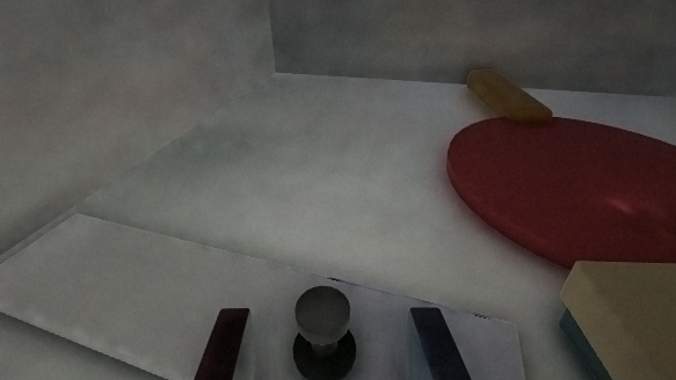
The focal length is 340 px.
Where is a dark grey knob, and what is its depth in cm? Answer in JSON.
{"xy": [329, 326], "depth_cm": 9.0}
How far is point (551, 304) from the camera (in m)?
0.128
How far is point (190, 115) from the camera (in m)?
0.276
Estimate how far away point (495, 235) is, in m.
0.161
